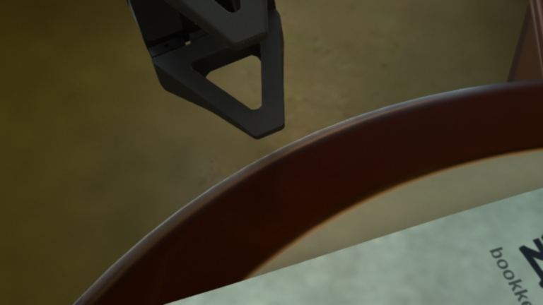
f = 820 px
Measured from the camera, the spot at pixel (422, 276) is 32 centimeters away.
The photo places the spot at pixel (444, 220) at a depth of 33 centimeters.
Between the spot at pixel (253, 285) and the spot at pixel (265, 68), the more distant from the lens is the spot at pixel (265, 68).
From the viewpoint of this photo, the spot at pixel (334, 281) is 32 centimeters away.
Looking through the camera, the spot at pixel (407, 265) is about 32 centimeters away.
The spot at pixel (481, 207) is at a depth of 34 centimeters.
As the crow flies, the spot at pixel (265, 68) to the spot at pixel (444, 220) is 11 centimeters.
